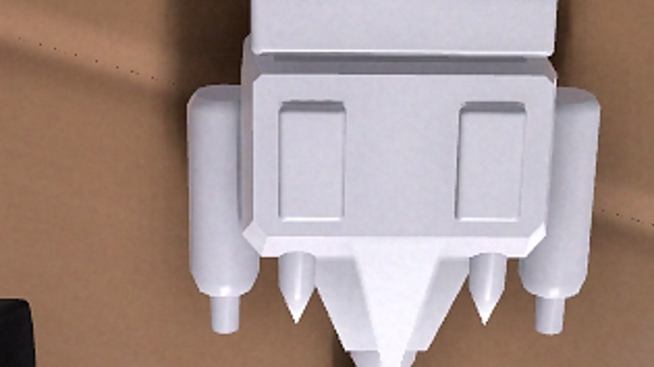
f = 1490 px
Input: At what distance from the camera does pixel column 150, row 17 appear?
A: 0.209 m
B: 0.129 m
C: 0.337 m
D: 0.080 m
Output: B
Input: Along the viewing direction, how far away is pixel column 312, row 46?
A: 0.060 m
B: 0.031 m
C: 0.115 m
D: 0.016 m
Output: C
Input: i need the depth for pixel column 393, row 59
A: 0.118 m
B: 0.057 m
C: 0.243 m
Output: A
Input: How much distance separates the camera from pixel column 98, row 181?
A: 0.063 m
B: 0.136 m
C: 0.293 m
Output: B
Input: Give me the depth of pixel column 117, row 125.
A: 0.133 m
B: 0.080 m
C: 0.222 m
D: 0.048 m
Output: A
